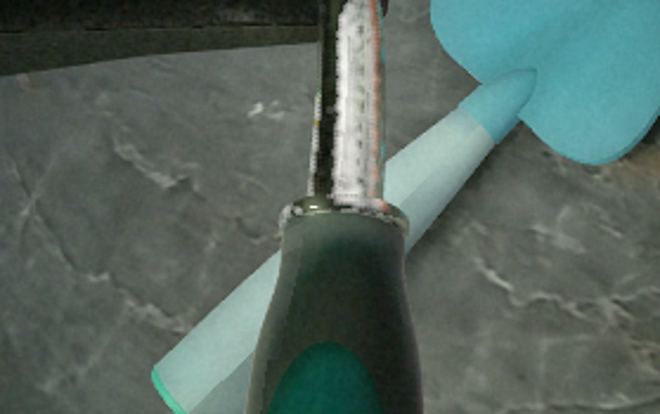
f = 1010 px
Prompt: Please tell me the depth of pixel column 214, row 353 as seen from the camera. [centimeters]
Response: About 24.9 centimetres from the camera.

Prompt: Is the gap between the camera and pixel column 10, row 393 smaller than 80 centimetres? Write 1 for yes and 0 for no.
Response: 1

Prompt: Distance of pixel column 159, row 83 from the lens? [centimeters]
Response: Approximately 34.0 centimetres.

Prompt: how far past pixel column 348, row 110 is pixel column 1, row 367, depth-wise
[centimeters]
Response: Pixel column 1, row 367 is farther by 21.5 centimetres.

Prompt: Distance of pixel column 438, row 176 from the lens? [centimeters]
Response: 24.9 centimetres.

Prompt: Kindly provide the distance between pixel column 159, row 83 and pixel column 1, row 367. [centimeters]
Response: Estimated: 10.6 centimetres.

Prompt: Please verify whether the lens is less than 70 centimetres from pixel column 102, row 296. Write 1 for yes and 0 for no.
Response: 1

